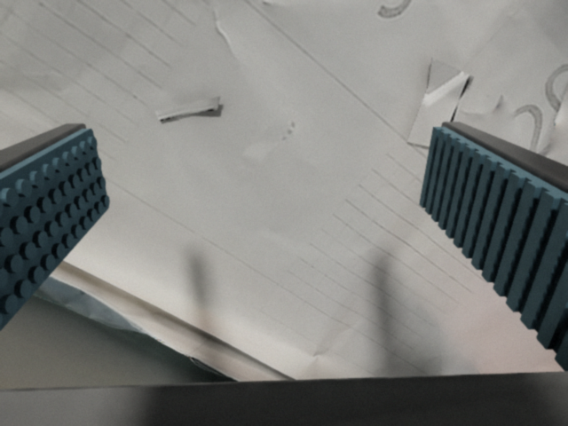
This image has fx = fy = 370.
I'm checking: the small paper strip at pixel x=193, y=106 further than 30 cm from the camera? Nope
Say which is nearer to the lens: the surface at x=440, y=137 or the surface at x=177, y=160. surface at x=440, y=137
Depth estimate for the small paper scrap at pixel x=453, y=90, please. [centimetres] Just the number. 16.6
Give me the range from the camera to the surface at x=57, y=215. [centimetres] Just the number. 7.7
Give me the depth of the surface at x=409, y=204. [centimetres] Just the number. 19.2
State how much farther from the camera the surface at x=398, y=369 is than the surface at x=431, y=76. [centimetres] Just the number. 7.4
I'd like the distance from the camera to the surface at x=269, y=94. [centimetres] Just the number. 16.5
